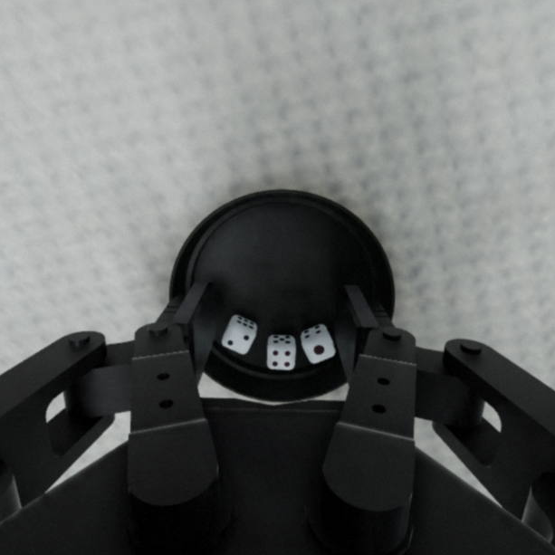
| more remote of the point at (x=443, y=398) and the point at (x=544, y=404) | the point at (x=443, y=398) |
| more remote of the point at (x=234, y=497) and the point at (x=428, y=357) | the point at (x=428, y=357) |
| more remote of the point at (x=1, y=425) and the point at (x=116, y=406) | the point at (x=116, y=406) |
